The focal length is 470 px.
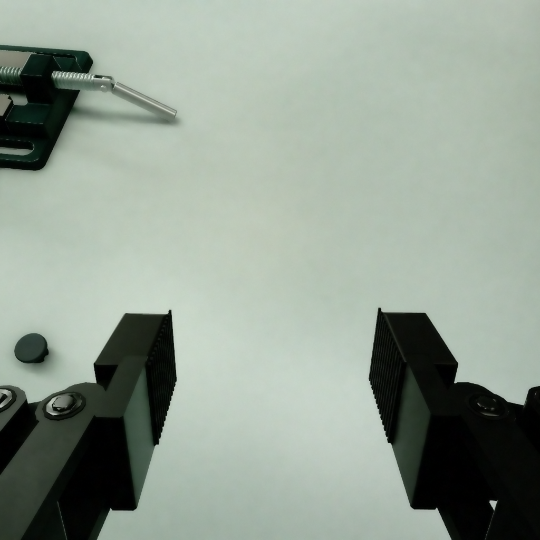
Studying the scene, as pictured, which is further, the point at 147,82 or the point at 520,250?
the point at 147,82

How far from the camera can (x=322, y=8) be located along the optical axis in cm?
47.6

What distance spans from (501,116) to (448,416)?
0.411m

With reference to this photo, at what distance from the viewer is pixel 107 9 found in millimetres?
477

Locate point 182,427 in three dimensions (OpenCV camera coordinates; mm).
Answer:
(-52, 94, 279)

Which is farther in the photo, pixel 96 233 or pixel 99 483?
pixel 96 233

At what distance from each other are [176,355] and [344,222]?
0.155 meters

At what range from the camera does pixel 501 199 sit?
0.360 m

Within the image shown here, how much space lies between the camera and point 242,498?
26.1cm

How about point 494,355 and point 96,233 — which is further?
point 96,233

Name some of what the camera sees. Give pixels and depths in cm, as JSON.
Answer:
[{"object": "bench vise", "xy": [52, 73], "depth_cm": 37.5}, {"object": "black rubber stopper", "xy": [29, 353], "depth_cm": 28.7}]

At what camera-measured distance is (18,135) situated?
0.381m

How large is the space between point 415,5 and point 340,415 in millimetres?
422

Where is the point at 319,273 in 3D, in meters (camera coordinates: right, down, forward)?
(0.035, 0.002, 0.329)

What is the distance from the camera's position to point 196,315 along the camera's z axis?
314 millimetres

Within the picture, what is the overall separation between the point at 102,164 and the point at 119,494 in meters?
0.350

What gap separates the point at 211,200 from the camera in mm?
360

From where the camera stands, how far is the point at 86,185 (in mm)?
368
